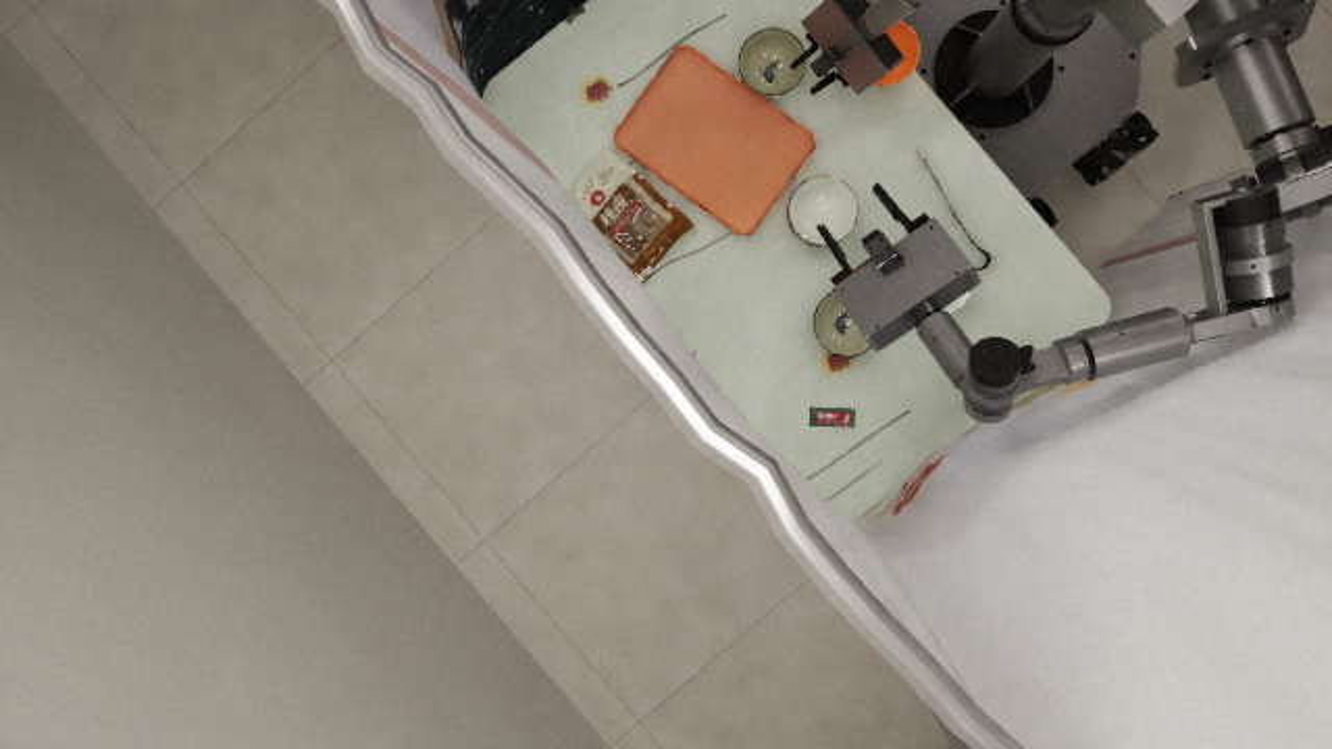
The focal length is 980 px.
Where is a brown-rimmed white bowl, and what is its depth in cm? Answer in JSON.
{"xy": [806, 211], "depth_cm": 166.2}
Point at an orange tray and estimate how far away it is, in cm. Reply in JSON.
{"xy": [733, 175], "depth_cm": 170.0}
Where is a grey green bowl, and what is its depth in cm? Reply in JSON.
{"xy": [762, 53], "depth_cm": 168.7}
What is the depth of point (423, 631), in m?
2.06
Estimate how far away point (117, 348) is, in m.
1.84
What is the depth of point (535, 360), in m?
2.47
